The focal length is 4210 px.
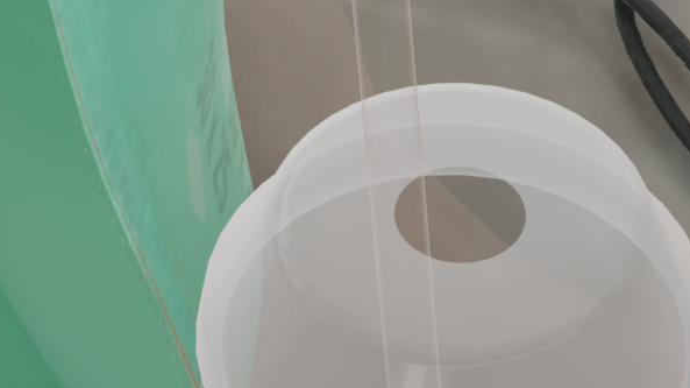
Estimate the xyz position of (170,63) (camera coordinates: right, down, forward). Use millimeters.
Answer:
(-36, -27, 860)

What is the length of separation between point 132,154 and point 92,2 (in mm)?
52

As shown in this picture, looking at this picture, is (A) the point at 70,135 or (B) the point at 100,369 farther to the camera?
(B) the point at 100,369

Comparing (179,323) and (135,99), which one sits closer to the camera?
(135,99)

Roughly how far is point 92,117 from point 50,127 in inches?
0.42

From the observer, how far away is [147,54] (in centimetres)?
84.1

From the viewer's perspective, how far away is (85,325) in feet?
3.020

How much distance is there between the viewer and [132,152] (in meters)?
0.845

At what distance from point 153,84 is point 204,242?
0.077 m

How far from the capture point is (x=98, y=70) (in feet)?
2.671

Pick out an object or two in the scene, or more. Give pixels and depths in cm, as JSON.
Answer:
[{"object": "clear drinking straw", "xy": [379, 65], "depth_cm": 73.3}]

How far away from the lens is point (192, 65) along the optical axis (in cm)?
88.4

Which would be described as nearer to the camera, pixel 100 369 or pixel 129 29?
pixel 129 29

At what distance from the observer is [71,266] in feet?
2.920

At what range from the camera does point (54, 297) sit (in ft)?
3.006

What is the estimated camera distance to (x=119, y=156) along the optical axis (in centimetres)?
83.8

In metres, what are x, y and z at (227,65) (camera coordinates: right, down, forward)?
(-0.026, -0.029, 0.950)
